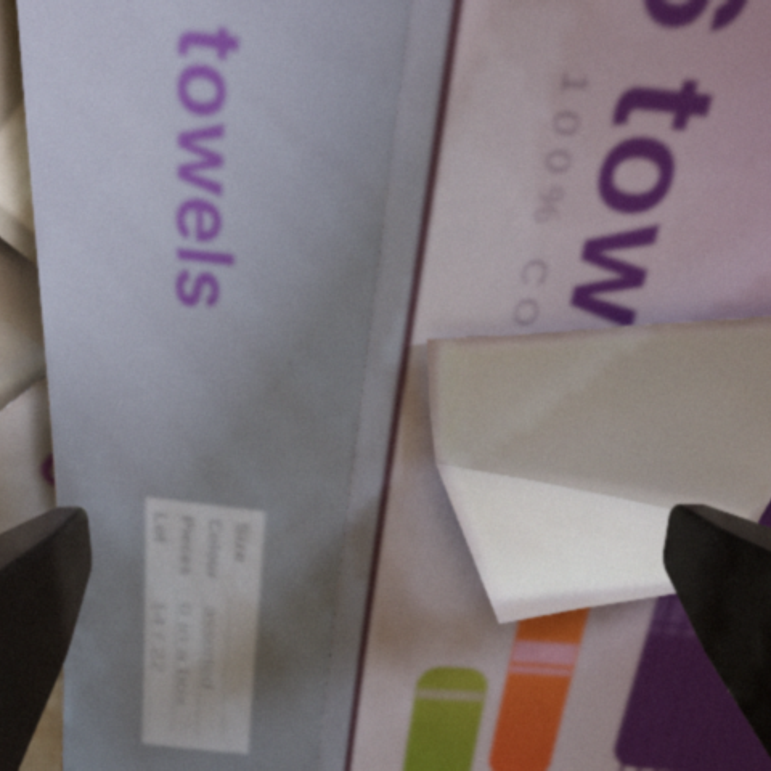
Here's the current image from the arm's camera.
Operator: Compute the displacement from the fingertips to the surface at (232, 339) in the end-effector frame. (Unit: inches)
Robot: left by 1.1, up by 0.5, forward by 2.8
Operator: How much left-right adjustment before the fingers are lined up with the surface at (739, 432), in inches?
Robot: right by 3.7
Operator: How far does the hand need to go straight ahead to be even with the surface at (739, 432), in inches? Just the number.
Robot: 2.7
